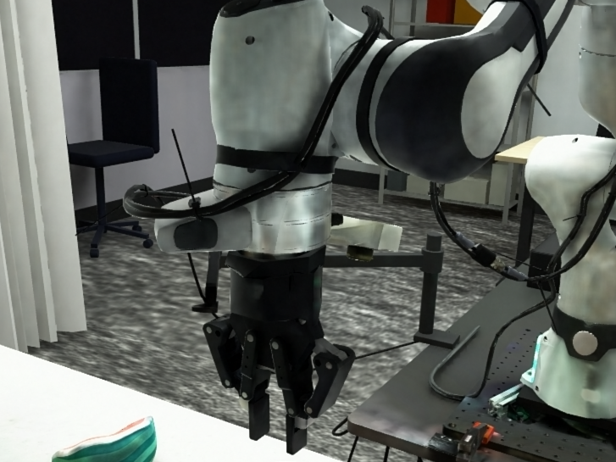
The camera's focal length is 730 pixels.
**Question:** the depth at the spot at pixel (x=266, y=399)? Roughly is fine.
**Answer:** 61 centimetres

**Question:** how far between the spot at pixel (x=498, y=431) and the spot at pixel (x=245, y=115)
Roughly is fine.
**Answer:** 73 centimetres

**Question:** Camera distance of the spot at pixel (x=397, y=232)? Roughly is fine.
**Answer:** 60 centimetres

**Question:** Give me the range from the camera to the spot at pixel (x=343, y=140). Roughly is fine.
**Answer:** 55 centimetres

